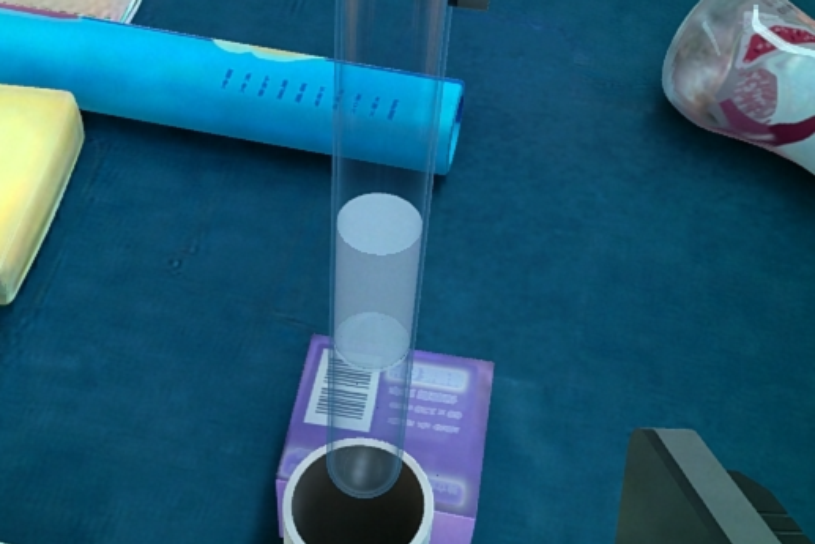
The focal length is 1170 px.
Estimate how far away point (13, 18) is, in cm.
57.1
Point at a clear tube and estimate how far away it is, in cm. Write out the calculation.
Location: (377, 308)
Endpoints: (331, 244), (425, 250)
Span in pixels = √((425 − 331)² + (250 − 244)²) = 94 px
Real span ≈ 2.0 cm
Distance = focal length × real span / span in pixels = 1170 × 2.0 / 94 = 24.9 cm
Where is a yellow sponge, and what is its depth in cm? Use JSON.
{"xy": [11, 183], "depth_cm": 51.5}
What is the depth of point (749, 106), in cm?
53.9
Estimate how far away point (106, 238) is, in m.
0.541
